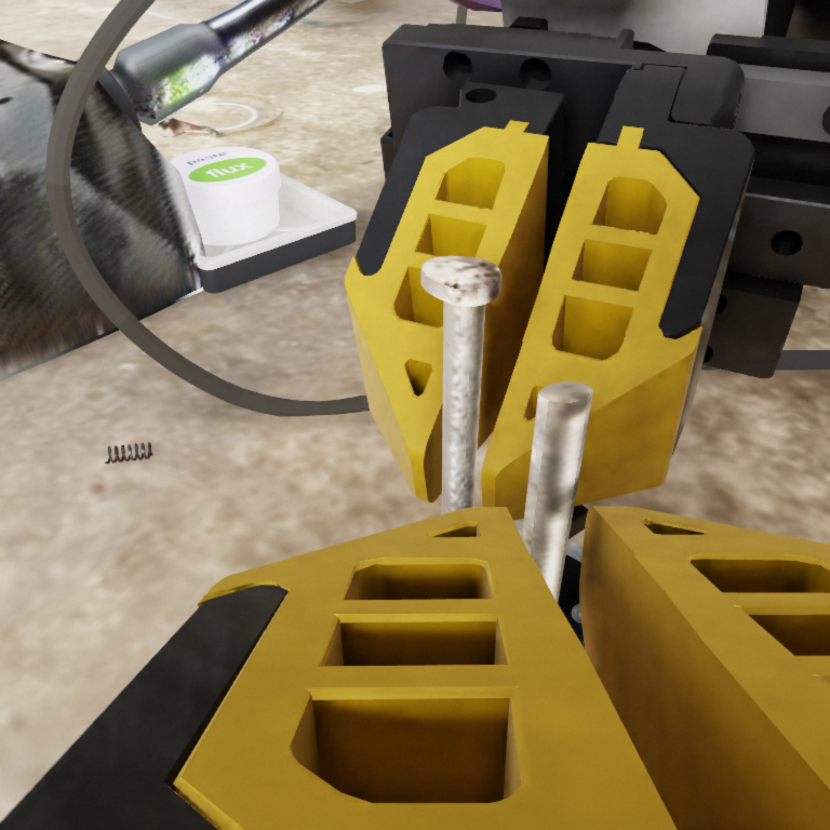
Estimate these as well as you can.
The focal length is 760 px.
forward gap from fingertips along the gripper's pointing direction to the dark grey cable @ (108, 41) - 0.118 m
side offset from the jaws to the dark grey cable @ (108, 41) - 0.085 m left
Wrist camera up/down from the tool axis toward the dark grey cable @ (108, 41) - up
